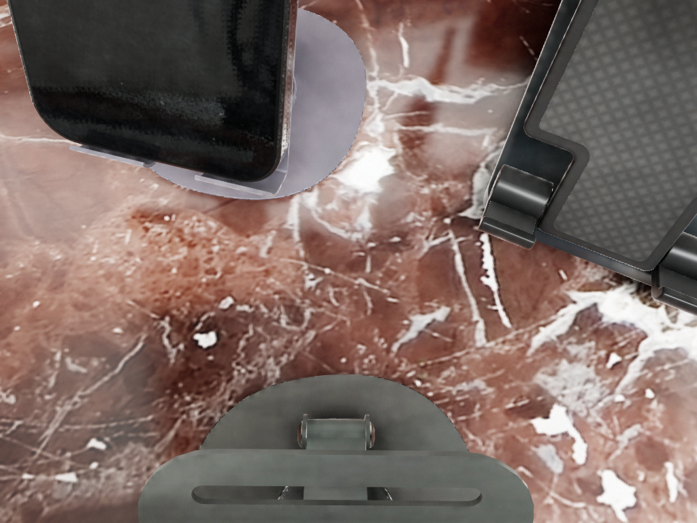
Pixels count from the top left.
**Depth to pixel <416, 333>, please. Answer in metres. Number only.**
0.188

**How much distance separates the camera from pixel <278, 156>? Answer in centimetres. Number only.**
16.1

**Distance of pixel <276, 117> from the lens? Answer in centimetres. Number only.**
15.3

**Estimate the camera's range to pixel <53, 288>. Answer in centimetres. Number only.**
19.1

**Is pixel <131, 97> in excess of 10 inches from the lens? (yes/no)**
no

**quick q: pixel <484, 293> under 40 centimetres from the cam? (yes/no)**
yes

